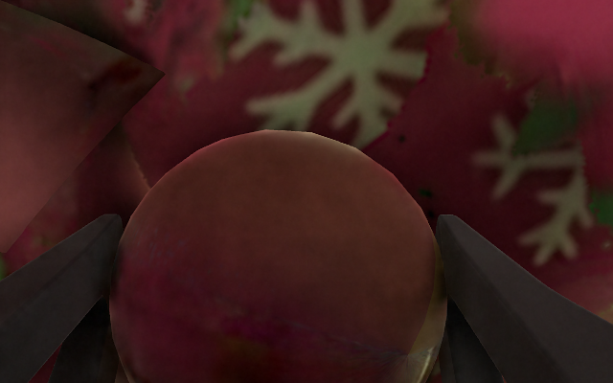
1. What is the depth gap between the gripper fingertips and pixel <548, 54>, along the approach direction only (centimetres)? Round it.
2
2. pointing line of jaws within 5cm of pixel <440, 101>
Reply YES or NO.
YES.
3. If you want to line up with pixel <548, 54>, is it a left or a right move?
right
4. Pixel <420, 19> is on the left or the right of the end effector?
right
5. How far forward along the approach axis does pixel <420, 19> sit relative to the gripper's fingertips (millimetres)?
19
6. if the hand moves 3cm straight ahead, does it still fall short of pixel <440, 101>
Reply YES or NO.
NO.
